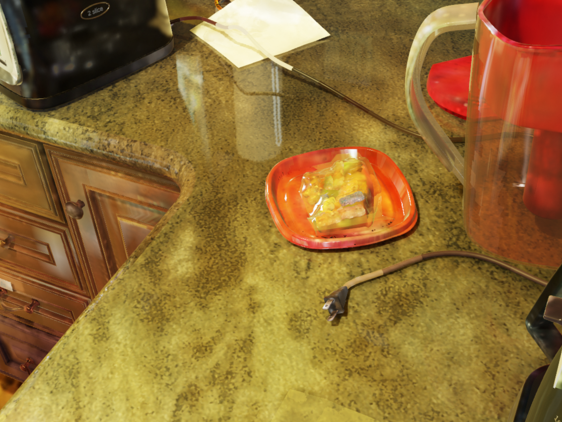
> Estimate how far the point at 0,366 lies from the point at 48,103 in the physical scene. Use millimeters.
around 846 mm
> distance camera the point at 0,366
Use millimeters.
around 1565 mm
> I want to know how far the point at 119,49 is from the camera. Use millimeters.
around 974 mm
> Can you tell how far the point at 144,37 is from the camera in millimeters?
around 995 mm
